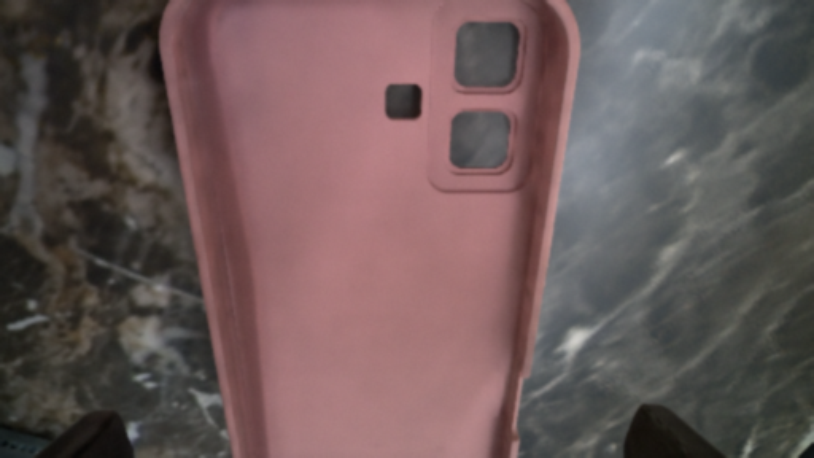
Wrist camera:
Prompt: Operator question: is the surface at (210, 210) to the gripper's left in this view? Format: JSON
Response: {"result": true}

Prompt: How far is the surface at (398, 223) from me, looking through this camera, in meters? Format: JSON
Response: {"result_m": 0.12}

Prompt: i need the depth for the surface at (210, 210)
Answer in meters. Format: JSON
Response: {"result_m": 0.12}

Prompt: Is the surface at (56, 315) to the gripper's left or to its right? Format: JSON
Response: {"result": "left"}

